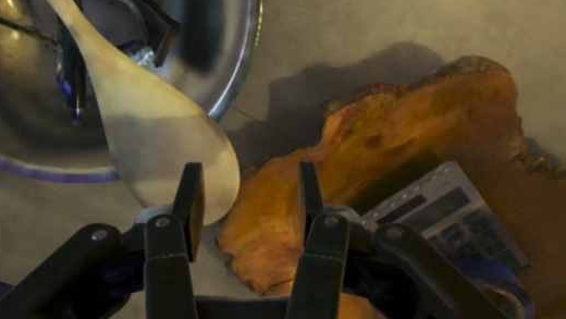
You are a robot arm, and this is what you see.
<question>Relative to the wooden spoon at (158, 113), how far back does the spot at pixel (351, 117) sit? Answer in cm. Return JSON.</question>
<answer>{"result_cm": 4.1}</answer>
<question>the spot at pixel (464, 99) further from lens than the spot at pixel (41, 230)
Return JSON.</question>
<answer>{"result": false}</answer>
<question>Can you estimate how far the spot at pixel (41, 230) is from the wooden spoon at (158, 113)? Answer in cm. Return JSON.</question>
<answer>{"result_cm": 18.2}</answer>
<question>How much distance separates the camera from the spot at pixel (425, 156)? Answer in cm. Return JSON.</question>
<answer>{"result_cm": 32.2}</answer>
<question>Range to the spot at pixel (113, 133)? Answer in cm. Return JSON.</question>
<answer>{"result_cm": 23.1}</answer>
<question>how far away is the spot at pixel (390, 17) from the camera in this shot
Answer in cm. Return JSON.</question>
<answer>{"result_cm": 30.2}</answer>
